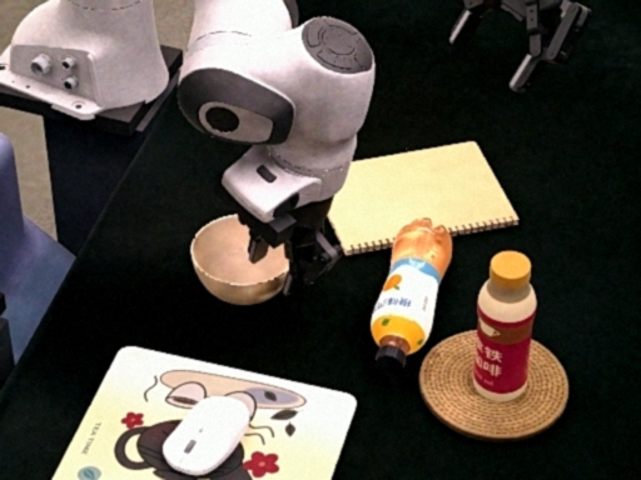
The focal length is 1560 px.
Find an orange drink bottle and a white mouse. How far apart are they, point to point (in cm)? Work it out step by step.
Orange drink bottle: pixel (417, 274), depth: about 168.2 cm
White mouse: pixel (228, 426), depth: about 155.4 cm
Difference across the image: about 24.7 cm
Depth difference = 168.2 - 155.4 = 12.8 cm
Total distance = sqrt(difference across the image^2 + depth difference^2) = sqrt(24.7^2 + 12.8^2) = 27.8 cm
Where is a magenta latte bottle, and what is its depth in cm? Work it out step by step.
Position in the image: (511, 315)
Edge pixels: (477, 337), (530, 344)
Span in the image = sqrt((530 - 477)^2 + (344 - 337)^2) = 53 px
Physical span: about 5.4 cm
Depth = focal length * physical span / span in the image = 1560 * 5.4 / 53 = 158.9 cm
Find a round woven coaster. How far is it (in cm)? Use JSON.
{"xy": [516, 423], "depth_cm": 159.4}
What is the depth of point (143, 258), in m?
1.783
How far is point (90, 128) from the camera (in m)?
1.989
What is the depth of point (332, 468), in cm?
155.2
